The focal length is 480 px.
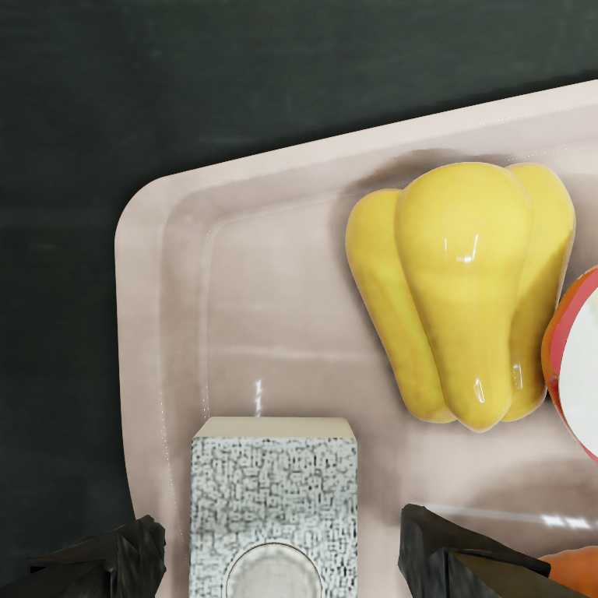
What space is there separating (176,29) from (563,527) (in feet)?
0.535

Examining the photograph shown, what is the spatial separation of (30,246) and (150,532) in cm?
9.0

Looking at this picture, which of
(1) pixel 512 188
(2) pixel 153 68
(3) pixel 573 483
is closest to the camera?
(1) pixel 512 188

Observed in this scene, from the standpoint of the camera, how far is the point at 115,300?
13.7 cm

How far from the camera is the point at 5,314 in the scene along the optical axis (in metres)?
0.144

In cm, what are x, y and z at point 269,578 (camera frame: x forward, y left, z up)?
(10.0, 0.6, -5.9)

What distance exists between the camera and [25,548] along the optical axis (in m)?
0.144

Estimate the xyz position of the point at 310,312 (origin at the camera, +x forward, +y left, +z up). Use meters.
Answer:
(0.124, -0.003, -0.004)

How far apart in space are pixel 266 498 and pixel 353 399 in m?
0.034

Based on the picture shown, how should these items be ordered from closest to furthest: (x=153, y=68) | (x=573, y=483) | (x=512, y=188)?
(x=512, y=188)
(x=573, y=483)
(x=153, y=68)

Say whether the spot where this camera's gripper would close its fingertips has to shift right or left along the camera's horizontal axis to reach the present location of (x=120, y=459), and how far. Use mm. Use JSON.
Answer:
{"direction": "left", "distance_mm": 48}

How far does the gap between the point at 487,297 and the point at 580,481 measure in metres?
0.056

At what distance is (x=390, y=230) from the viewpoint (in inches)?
3.98

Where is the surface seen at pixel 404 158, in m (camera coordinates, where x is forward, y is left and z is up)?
(0.113, -0.025, 0.033)

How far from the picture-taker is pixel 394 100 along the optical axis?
12.2cm

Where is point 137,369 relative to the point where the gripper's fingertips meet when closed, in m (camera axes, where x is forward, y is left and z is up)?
(0.008, 0.038, 0.038)

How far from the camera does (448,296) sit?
9.4cm

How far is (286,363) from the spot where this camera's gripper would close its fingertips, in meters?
0.041

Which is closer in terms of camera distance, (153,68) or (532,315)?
(532,315)

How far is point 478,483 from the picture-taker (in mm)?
117

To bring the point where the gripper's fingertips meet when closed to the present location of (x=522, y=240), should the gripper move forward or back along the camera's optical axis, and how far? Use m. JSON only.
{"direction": "back", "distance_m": 0.021}

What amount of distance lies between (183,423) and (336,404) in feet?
0.133

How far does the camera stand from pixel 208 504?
0.101 meters

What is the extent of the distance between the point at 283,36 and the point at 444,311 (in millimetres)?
86

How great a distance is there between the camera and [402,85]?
0.399 ft

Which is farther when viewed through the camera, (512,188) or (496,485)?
(496,485)
